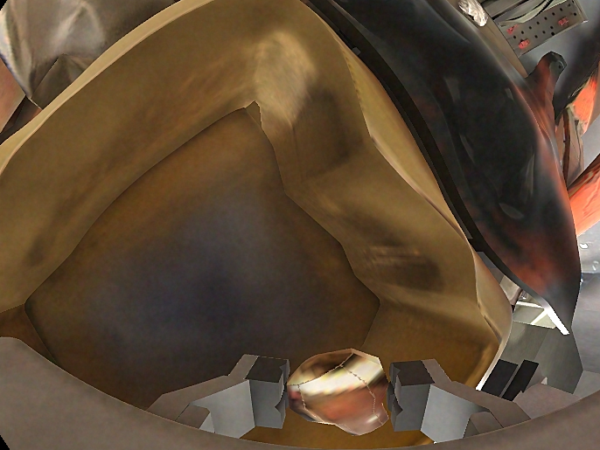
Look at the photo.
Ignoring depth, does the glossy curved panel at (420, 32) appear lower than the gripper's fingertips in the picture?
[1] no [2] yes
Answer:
[1]
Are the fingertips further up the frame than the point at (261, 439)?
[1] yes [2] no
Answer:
[1]
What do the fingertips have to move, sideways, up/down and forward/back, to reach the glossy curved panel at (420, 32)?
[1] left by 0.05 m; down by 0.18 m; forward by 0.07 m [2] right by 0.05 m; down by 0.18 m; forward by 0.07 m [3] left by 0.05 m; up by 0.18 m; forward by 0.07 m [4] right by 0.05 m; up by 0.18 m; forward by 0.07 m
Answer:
[4]
